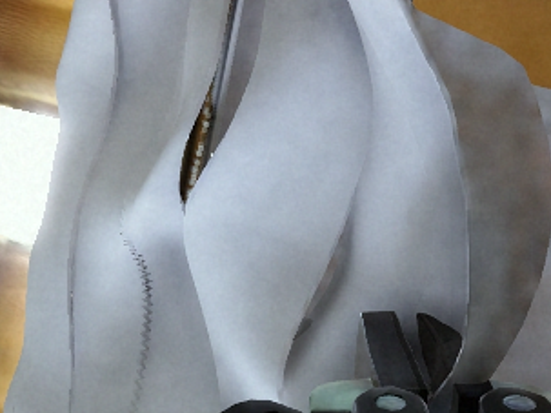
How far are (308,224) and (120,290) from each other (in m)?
0.074

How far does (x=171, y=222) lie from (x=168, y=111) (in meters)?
0.030

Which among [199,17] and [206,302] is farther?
[206,302]

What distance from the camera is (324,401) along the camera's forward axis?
0.135m

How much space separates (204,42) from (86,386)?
4.63 inches

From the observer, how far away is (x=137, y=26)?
21.7 centimetres

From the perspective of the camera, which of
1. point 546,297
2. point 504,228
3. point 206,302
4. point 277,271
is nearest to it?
point 504,228

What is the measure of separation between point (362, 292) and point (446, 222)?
27mm

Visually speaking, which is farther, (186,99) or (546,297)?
(546,297)

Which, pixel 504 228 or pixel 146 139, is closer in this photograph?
pixel 504 228

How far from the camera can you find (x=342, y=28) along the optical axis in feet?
0.557

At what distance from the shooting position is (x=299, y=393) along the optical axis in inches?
7.07

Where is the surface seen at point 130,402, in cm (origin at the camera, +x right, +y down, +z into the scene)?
(-4.2, 5.7, 23.6)

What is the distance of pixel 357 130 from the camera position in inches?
6.91

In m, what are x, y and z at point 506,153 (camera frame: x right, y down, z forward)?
(0.036, -0.008, 0.130)

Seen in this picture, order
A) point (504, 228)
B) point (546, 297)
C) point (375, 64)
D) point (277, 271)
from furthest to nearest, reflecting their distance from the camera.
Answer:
point (546, 297), point (277, 271), point (375, 64), point (504, 228)

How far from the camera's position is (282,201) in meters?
0.189

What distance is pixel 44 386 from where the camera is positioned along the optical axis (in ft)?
0.824

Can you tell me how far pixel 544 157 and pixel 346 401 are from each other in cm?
5.1

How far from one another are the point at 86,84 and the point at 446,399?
5.47 inches

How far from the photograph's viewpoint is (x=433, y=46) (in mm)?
127

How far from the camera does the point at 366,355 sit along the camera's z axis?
0.153 metres

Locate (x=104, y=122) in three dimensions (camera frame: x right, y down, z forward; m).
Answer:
(-0.048, -0.023, 0.229)
